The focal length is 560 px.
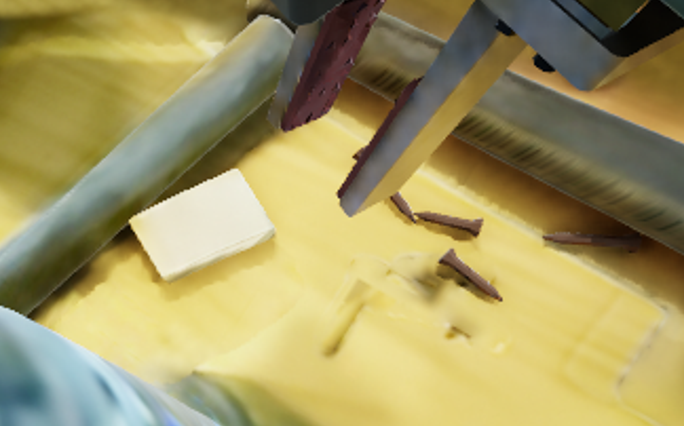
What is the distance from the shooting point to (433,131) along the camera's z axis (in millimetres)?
136

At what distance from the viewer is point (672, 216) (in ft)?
0.762

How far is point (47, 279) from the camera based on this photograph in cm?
21.4

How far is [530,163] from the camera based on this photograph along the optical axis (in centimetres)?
24.3

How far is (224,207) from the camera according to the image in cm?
23.7

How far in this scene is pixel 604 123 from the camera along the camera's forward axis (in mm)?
240

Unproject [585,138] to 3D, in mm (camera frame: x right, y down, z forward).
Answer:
(78, -23, 237)

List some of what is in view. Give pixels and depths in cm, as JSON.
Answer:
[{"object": "small pale block", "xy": [233, 224], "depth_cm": 23.4}]

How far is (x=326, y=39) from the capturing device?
0.138 metres

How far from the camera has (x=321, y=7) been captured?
3.21 inches
